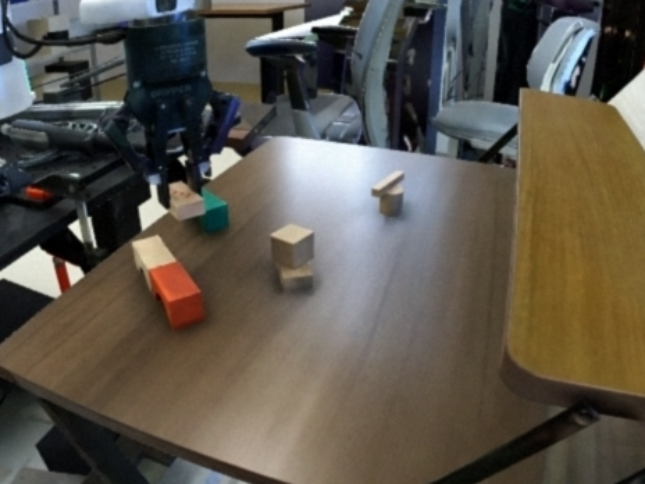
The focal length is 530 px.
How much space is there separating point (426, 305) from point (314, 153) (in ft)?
1.371

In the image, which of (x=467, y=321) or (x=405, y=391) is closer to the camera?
(x=405, y=391)

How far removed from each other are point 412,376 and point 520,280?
150mm

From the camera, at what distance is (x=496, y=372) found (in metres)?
0.398

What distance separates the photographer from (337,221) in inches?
24.57

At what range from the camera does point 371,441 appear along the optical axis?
34.0 centimetres

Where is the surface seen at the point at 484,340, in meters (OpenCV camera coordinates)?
(0.137, 0.083, 0.433)

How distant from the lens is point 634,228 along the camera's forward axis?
33.7cm

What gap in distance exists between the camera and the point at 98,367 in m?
0.396

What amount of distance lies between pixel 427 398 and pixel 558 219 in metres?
0.160

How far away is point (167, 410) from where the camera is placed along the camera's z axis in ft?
1.182

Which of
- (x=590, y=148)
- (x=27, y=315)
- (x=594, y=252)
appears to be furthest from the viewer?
(x=27, y=315)

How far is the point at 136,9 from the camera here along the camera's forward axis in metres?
0.343

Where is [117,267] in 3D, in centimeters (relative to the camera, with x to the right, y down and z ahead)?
(-21.5, 2.7, 53.0)

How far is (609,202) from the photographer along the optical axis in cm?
37.5

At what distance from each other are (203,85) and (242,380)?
263mm

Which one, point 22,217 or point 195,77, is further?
point 22,217
